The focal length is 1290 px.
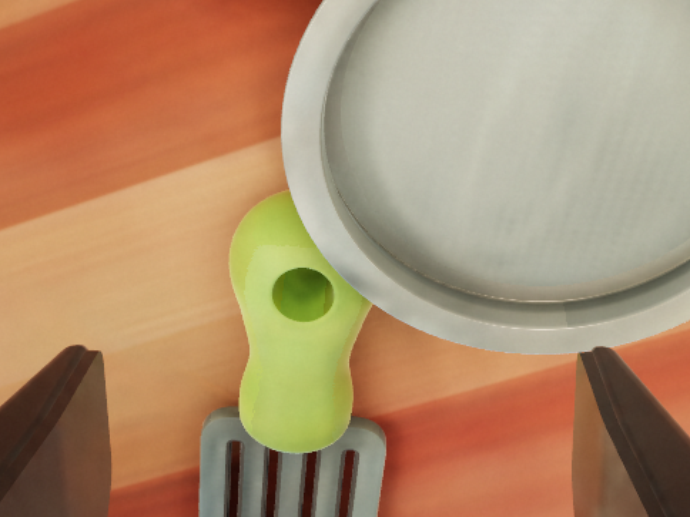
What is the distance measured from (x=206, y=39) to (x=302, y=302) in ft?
0.13

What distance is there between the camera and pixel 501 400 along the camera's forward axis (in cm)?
22.4

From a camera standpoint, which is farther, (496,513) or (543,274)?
(496,513)

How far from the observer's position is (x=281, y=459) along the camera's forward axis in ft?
0.75

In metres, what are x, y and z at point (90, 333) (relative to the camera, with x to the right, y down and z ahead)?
(-0.043, 0.013, 0.219)

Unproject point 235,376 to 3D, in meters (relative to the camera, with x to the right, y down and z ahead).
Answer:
(-0.019, 0.020, 0.223)

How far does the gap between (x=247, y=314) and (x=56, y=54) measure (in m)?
0.05

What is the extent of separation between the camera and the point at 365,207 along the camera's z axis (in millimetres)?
170

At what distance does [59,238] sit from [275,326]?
42 mm

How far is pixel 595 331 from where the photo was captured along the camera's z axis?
6.82 inches

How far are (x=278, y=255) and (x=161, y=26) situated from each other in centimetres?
3.7

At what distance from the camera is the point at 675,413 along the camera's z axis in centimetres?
22.4

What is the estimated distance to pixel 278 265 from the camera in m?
0.18

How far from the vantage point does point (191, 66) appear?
18.8 cm

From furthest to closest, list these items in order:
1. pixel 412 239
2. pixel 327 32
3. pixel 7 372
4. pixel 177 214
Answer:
1. pixel 7 372
2. pixel 177 214
3. pixel 412 239
4. pixel 327 32

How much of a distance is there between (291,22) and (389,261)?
3.9 centimetres

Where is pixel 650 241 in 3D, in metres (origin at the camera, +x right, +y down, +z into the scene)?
(0.041, -0.002, 0.172)

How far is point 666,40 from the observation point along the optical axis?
15.4 centimetres

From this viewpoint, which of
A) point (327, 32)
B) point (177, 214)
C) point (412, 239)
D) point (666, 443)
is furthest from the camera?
point (177, 214)

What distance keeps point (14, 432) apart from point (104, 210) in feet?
0.39

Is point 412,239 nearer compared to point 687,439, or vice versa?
point 687,439

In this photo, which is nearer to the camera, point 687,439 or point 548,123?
point 687,439

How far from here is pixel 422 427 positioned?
0.23 metres
